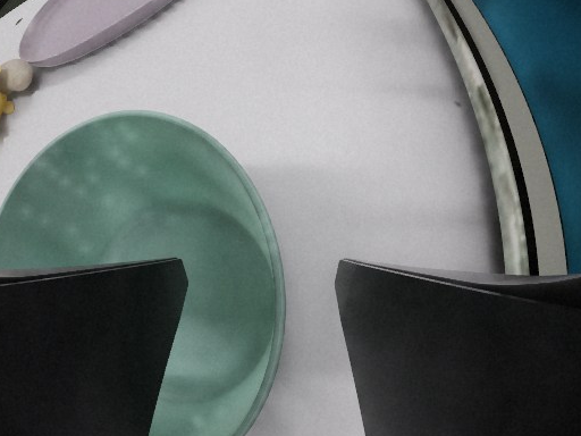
(1) Between the spot at x=390, y=89 and the spot at x=531, y=263, which is further from where the shot was taken? Tell me briefly.
Solution: The spot at x=390, y=89, by depth.
(2) Between the spot at x=260, y=115 and the spot at x=277, y=388, which is further from where the shot was taken? Tell me briefly.
Solution: The spot at x=260, y=115, by depth.
(3) Between the spot at x=300, y=369 and the spot at x=139, y=153, which is further from where the shot was taken? Tell me briefly.
Solution: The spot at x=300, y=369, by depth.
(4) The spot at x=390, y=89 is how far from the spot at x=154, y=201, in inches? A rough figure will do. Tell me briefly.
Solution: Around 6 in, point to point.
(5) What's the length of the vector from the spot at x=531, y=263 to the spot at x=300, y=369, in inches? A rough figure will do. Tell me briefly.
Solution: Estimated: 5 in.
